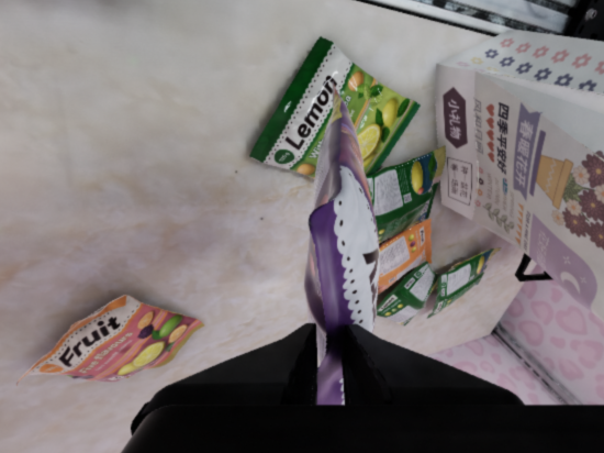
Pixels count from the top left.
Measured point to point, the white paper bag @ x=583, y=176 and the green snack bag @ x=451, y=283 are 38.5 cm apart.
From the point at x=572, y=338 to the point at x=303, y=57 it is 95.7 cm.
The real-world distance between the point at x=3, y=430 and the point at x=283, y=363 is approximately 59.0 cm.
